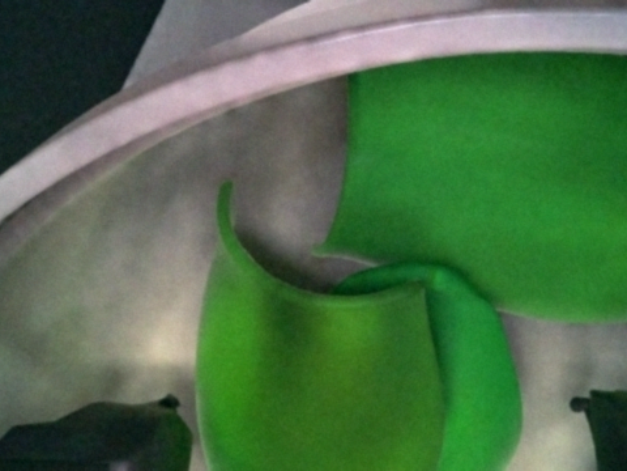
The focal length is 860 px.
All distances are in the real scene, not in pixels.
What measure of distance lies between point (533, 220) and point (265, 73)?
51 mm

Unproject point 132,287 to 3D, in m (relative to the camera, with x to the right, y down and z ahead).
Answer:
(-0.024, 0.007, 0.113)

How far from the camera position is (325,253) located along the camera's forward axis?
0.318 ft

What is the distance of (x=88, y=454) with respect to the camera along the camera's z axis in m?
0.080

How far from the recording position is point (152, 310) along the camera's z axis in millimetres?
116

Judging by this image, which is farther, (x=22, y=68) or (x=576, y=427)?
(x=22, y=68)

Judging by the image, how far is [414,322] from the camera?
0.289 feet

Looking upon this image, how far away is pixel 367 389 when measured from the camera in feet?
0.298

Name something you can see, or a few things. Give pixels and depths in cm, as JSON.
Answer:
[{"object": "green toy corn husk leaf", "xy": [277, 415], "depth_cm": 9.5}]

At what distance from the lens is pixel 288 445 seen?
0.096 metres

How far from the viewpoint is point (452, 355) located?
9.8cm

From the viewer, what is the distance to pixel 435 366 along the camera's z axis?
92mm

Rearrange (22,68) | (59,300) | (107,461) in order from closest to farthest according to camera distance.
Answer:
(107,461) < (59,300) < (22,68)

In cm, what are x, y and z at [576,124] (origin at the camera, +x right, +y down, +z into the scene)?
(2.6, -1.1, 8.6)

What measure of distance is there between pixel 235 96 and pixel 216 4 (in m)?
0.060

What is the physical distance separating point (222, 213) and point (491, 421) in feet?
0.133

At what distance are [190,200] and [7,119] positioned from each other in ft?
0.183
